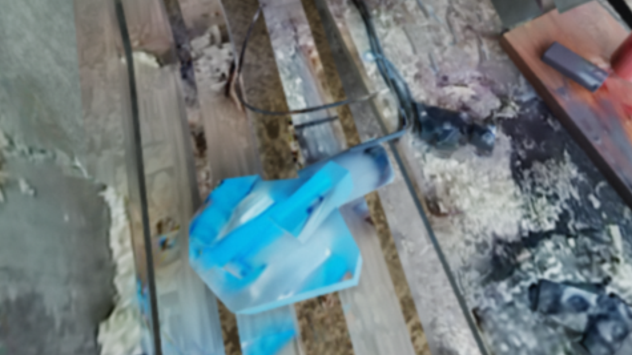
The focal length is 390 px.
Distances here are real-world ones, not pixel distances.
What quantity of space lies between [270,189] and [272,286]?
113mm

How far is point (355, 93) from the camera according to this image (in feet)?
4.593

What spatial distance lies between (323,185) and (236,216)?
12.7 centimetres

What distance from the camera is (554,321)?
420 millimetres

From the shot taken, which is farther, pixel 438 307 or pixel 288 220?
pixel 438 307

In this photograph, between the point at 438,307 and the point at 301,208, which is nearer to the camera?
the point at 301,208

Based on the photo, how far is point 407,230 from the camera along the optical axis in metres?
1.214

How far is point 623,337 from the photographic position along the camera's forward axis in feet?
1.291

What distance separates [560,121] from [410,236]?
761 millimetres

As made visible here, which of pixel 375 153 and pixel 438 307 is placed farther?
pixel 438 307

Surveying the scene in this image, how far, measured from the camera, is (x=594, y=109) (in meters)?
0.469

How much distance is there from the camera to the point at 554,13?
524mm

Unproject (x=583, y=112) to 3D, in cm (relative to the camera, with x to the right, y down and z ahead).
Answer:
(35.0, -8.5, 47.1)

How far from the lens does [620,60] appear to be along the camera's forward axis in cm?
45.6

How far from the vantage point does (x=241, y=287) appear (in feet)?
1.506

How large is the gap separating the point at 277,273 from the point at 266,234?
46mm

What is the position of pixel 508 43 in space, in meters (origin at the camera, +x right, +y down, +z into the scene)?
(0.275, -0.192, 0.522)
